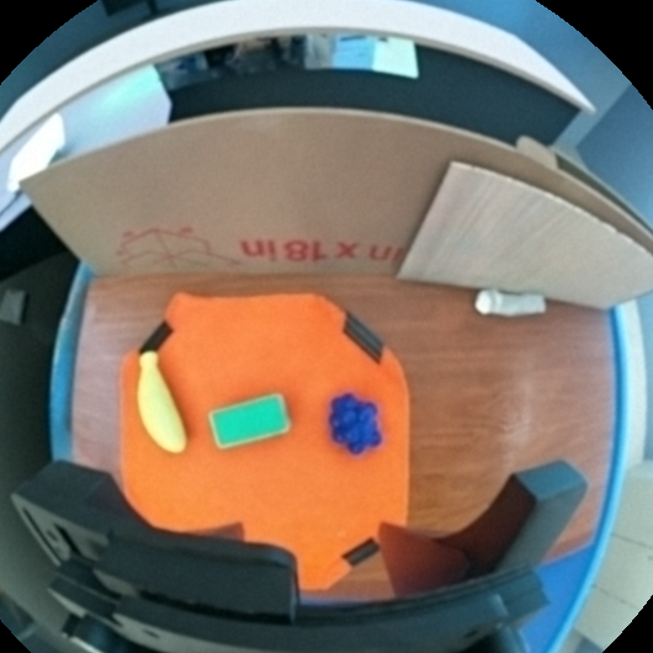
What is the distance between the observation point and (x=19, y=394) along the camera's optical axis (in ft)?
0.840

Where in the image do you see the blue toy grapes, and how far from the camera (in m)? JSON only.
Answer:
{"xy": [346, 426], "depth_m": 0.226}

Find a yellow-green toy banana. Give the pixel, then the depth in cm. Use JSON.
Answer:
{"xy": [168, 433], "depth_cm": 20.8}

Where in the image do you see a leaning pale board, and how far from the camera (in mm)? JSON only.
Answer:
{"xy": [563, 245], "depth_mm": 197}

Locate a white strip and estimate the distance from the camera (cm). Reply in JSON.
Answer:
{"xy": [504, 307], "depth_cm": 28.7}

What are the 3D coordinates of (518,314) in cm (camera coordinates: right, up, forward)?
(23.1, 1.9, 29.2)

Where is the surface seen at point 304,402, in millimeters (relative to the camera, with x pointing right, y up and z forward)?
(-20, -69, 253)

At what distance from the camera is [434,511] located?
0.233m

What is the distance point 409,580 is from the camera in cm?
7.7

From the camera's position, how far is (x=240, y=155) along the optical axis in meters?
0.154

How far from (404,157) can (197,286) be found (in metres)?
0.232

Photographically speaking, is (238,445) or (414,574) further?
(238,445)

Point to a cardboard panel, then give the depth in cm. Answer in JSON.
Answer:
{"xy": [105, 205], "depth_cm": 17.3}

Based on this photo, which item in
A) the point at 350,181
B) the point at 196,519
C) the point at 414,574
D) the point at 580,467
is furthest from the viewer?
the point at 580,467

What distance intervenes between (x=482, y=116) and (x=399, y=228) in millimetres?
1102

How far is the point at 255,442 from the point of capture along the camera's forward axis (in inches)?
9.51

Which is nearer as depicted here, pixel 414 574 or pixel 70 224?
pixel 414 574

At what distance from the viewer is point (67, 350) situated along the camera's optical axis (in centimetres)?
25.4

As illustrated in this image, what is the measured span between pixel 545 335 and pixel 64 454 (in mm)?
624

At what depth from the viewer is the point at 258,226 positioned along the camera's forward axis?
21.9 cm

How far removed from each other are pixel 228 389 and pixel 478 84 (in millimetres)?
1192

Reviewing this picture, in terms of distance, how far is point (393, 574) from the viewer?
0.306 feet
